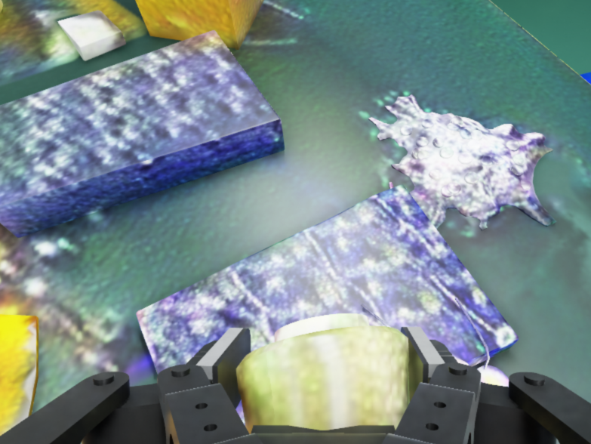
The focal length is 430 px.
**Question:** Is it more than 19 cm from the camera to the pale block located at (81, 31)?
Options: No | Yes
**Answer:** Yes

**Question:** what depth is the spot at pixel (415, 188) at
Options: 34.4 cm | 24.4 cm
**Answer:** 34.4 cm

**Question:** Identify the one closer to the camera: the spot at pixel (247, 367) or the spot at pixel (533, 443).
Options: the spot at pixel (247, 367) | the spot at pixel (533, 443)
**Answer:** the spot at pixel (533, 443)

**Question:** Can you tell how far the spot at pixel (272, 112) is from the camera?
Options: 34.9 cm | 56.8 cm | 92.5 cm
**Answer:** 34.9 cm

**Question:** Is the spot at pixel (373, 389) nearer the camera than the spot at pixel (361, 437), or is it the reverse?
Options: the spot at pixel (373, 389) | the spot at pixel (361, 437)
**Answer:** the spot at pixel (361, 437)

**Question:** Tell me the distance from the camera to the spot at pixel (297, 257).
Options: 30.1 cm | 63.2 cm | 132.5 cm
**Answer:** 30.1 cm

